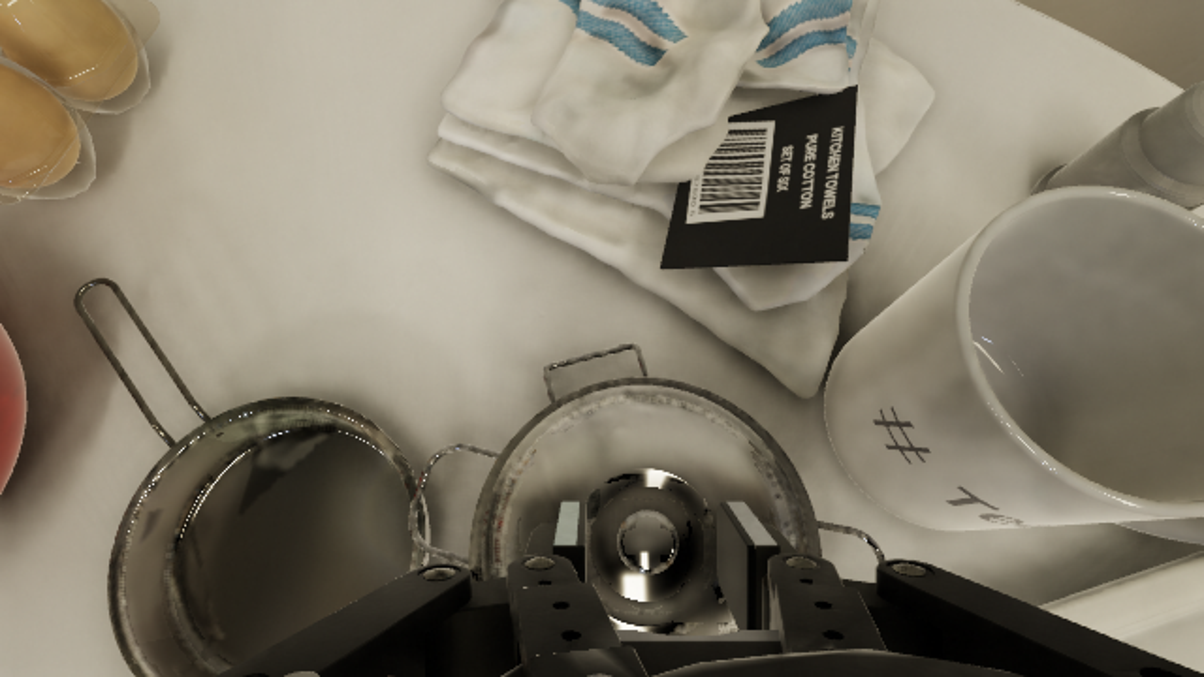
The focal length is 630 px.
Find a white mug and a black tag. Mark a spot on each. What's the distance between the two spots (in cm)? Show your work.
White mug: pixel (1101, 337), depth: about 19.9 cm
Black tag: pixel (789, 190), depth: about 21.3 cm
Difference in the image plane: about 10.6 cm
Depth difference = 21.3 - 19.9 = 1.4 cm
Distance = sqrt(difference in the image plane^2 + depth difference^2) = sqrt(10.6^2 + 1.4^2) = 10.7 cm
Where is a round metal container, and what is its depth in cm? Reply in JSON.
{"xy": [815, 535], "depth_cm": 18.3}
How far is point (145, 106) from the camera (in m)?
0.282
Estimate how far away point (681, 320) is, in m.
0.250
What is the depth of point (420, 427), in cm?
23.6
